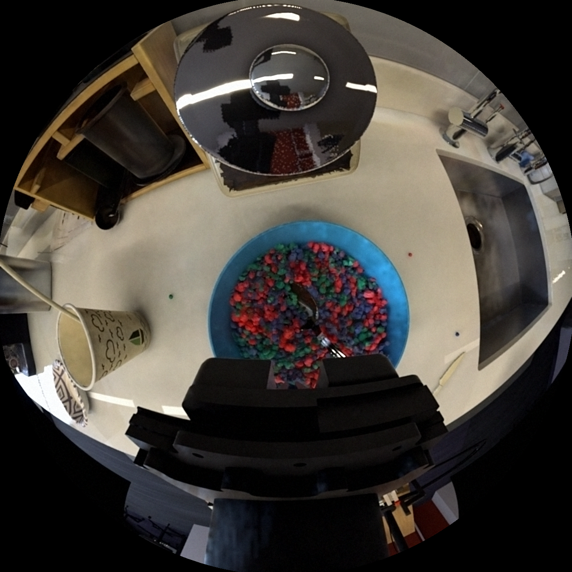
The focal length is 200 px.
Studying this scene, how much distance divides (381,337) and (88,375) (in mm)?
321

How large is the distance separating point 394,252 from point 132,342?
13.13 inches

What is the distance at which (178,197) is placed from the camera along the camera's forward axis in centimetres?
22.9

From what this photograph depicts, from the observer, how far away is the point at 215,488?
26 millimetres

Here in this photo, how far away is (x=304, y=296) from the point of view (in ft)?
0.61

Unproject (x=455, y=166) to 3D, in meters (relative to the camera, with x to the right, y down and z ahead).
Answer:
(0.385, -0.271, 0.279)

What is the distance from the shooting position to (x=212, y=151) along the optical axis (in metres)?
0.10

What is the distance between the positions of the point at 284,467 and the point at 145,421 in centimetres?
3.6

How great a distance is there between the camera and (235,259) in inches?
6.37

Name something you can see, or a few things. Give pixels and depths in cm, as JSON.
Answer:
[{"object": "black cylindrical container", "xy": [143, 137], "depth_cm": 13.5}, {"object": "blue bowl", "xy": [393, 291], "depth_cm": 16.5}, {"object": "patterned paper cup", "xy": [95, 355], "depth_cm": 11.3}]

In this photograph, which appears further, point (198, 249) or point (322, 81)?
point (198, 249)

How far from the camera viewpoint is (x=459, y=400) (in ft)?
0.69

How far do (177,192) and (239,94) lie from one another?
20.2cm

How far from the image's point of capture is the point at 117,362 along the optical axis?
14.8 centimetres

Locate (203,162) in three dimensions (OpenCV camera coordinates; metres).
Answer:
(-0.107, -0.162, 0.212)

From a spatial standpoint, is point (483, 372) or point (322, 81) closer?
point (322, 81)

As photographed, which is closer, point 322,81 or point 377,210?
point 322,81

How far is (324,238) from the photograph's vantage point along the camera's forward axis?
176mm
